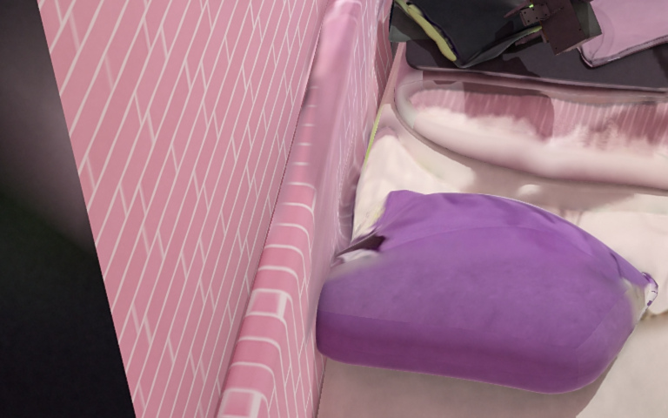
The purple pillow seen at (x=433, y=310) sits 7 feet from the camera.
The distance separating the purple pillow seen at (x=433, y=310) and the surface at (x=653, y=25) is roughly 3 feet.
By my estimate, the surface at (x=611, y=67) is 9 feet from the camera.
In this image, the depth of the surface at (x=428, y=293) is roughly 7 feet.
